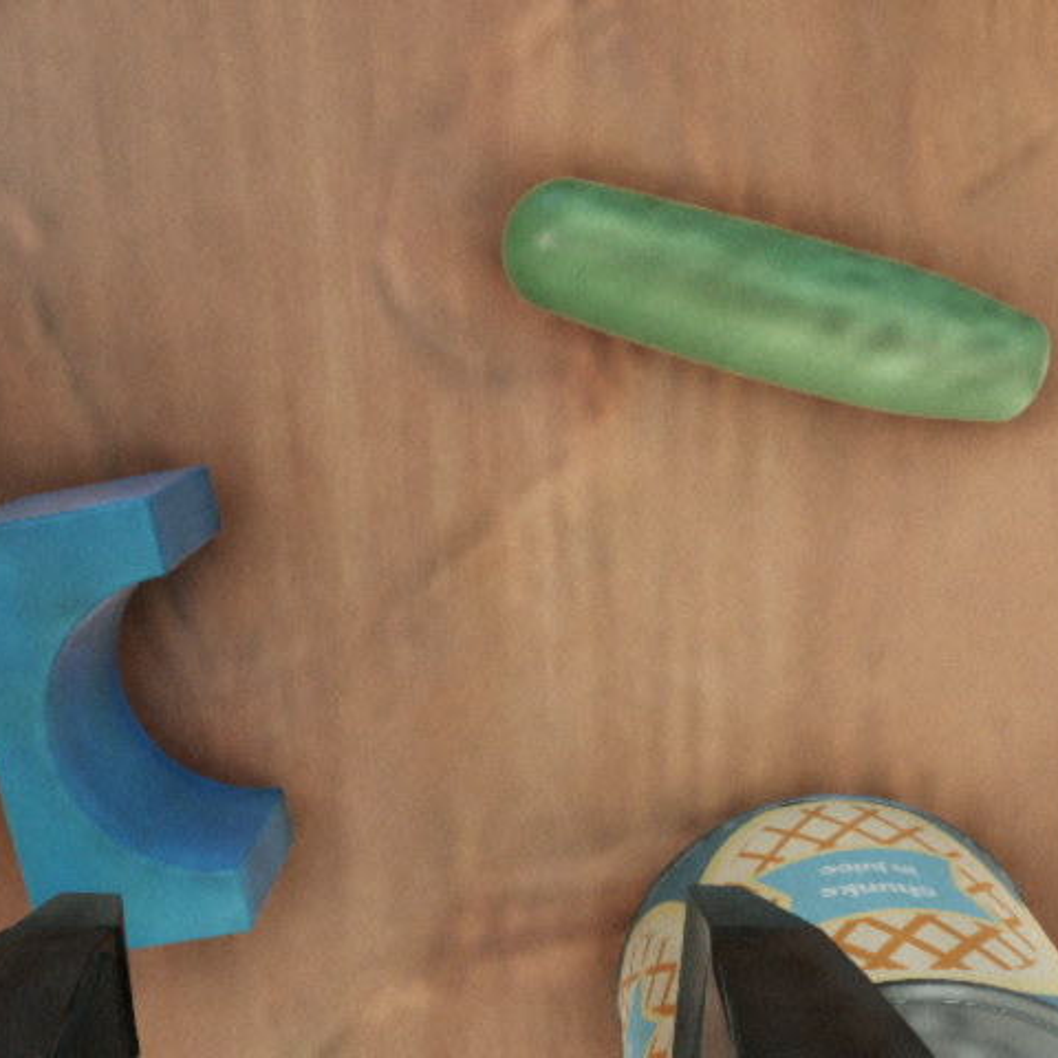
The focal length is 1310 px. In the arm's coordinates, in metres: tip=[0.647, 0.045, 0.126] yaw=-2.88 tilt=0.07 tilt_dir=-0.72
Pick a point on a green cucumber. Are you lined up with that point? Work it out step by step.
Green cucumber: pixel (918, 353)
Going straight down, the gripper lands at: (471, 711)
Offset right in the image ≈ 0.058 m
Offset up in the image ≈ 0.055 m
Image right, in the arm's axes = (cos(yaw), sin(yaw)) = (cos(-2.88), sin(-2.88)) = (-0.966, -0.259)
Image up, in the arm's axes = (-sin(yaw), cos(yaw)) = (0.259, -0.966)
Move = offset right · image right + offset up · image up = 0.058 · (-0.966, -0.259) + 0.055 · (0.259, -0.966) = (-0.042, -0.068) m
Target = tip + move = (0.647, 0.045) + (-0.042, -0.068) = (0.605, -0.023) m
Distance to move = √((-0.042)² + (-0.068)²) = 0.080 m
Lined up (within 0.02 m)? 0.080 ≥ 0.02, so no
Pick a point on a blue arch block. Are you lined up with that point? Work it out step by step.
Blue arch block: pixel (65, 560)
Going straight down, the gripper lands at: (471, 711)
Offset right in the image ≈ -0.049 m
Offset up in the image ≈ 0.030 m
Image right, in the arm's axes = (cos(yaw), sin(yaw)) = (cos(-2.88), sin(-2.88)) = (-0.966, -0.259)
Image up, in the arm's axes = (-sin(yaw), cos(yaw)) = (0.259, -0.966)
Move = offset right · image right + offset up · image up = -0.049 · (-0.966, -0.259) + 0.030 · (0.259, -0.966) = (0.055, -0.016) m
Target = tip + move = (0.647, 0.045) + (0.055, -0.016) = (0.702, 0.029) m
Distance to move = √(0.055² + (-0.016)²) = 0.057 m
Lined up (within 0.02 m)? 0.057 ≥ 0.02, so no
